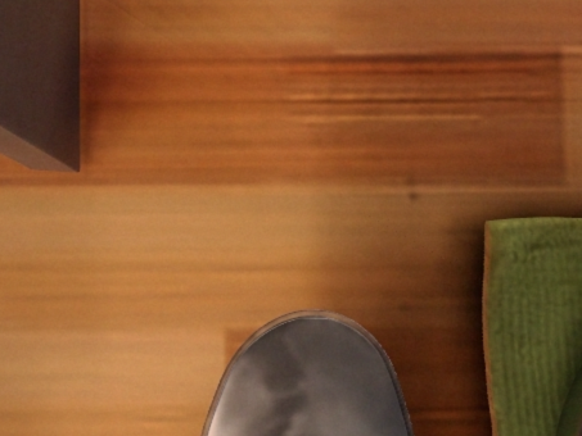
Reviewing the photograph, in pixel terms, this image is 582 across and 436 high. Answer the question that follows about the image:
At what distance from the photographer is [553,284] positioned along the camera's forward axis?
202 millimetres

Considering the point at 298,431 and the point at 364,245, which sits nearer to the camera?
the point at 298,431

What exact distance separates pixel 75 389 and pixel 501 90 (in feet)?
0.367

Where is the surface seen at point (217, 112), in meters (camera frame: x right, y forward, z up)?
(-0.016, 0.213, 0.023)

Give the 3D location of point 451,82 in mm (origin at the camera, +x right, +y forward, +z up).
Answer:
(35, 213, 30)

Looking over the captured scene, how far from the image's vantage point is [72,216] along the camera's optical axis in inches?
8.31

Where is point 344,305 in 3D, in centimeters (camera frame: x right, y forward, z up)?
(1.2, 21.0, -1.9)

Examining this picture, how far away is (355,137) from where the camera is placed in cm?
21.3

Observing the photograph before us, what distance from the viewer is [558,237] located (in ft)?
0.663

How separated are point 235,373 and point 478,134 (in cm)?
9.3

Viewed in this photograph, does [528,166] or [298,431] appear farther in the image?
[528,166]

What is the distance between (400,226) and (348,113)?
1.06 inches

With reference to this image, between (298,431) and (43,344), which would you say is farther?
(43,344)

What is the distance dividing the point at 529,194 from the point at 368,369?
8.2 centimetres

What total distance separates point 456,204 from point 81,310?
0.083m

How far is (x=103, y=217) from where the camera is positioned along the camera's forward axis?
0.693 ft

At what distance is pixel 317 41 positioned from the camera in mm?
214

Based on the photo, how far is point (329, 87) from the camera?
213 millimetres

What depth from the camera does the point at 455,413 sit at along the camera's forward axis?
209mm

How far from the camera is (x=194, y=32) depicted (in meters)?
0.214
